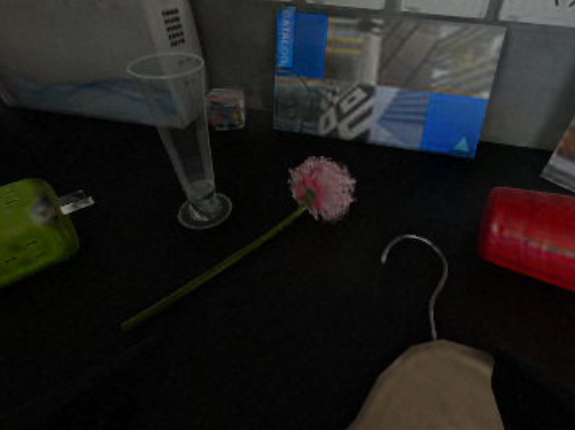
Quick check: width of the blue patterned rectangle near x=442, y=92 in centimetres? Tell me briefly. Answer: About 14.5 cm across.
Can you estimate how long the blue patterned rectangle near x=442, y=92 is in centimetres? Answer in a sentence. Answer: It measures roughly 25.0 cm.
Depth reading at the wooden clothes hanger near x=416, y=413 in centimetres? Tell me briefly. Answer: Approximately 18.1 cm.
